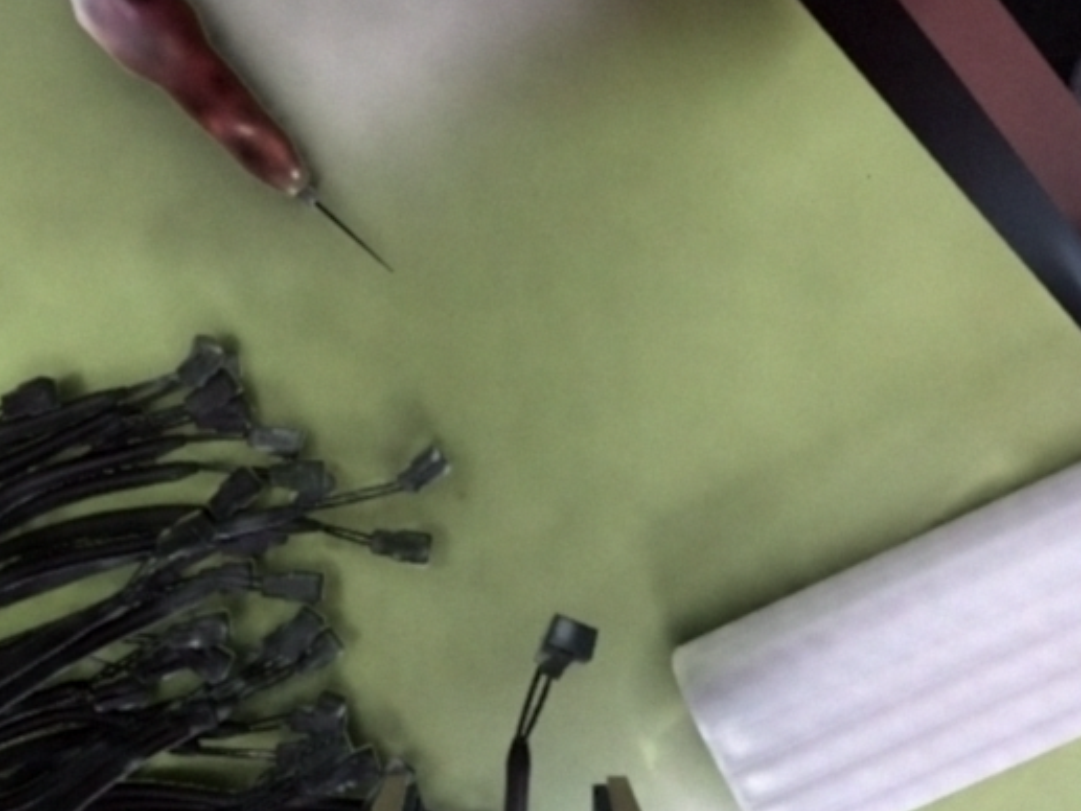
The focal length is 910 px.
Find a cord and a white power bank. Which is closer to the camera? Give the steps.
Cord: pixel (569, 634), depth: about 16.6 cm
White power bank: pixel (858, 697), depth: about 25.9 cm
Comparison: 16.6 < 25.9
Answer: cord
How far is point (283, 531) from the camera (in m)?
0.264
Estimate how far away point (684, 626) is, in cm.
28.7
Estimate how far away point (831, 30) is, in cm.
25.3
